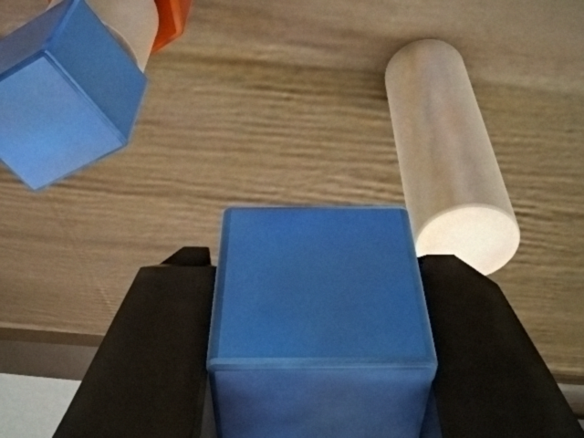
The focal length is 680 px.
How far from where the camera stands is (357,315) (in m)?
0.090

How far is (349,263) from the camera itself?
0.317 feet

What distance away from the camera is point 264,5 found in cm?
23.8

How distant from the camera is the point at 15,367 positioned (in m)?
0.382

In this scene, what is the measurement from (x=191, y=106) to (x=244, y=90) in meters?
0.022

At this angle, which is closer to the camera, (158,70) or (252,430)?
(252,430)

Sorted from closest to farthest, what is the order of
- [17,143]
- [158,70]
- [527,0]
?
[17,143], [527,0], [158,70]

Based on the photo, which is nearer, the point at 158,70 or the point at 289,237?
the point at 289,237

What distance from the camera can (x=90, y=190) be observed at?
29.5 cm

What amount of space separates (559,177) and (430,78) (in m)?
0.095

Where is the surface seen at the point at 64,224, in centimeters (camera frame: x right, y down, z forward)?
(-10.3, 0.2, 30.9)

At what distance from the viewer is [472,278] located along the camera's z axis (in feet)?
0.330

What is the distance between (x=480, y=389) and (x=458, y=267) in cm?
2.1

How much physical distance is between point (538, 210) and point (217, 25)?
0.525 ft

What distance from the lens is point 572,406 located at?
401 millimetres

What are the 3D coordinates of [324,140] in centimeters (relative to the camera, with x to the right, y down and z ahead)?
(1.3, -3.2, 27.6)

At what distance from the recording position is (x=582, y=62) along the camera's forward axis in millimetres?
251

